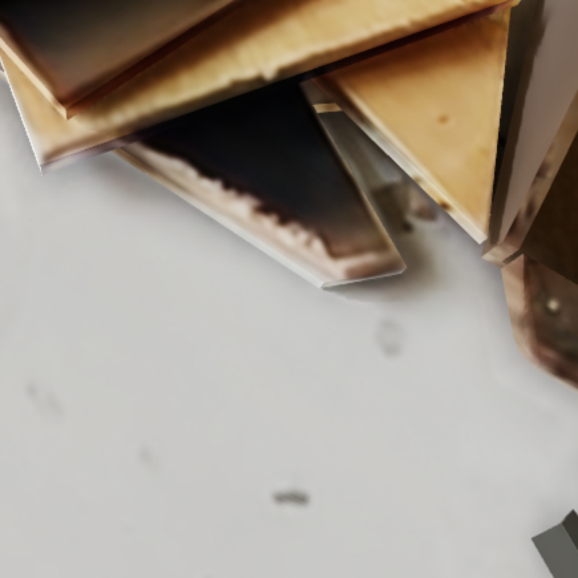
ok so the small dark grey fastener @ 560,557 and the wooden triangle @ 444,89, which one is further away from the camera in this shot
the wooden triangle

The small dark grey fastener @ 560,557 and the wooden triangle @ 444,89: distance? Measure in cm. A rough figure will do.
11 cm

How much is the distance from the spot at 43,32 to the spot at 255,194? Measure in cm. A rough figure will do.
6 cm

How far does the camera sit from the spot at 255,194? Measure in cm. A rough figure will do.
16 cm

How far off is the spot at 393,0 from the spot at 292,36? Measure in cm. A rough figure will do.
3 cm

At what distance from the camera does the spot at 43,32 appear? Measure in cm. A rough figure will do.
15 cm

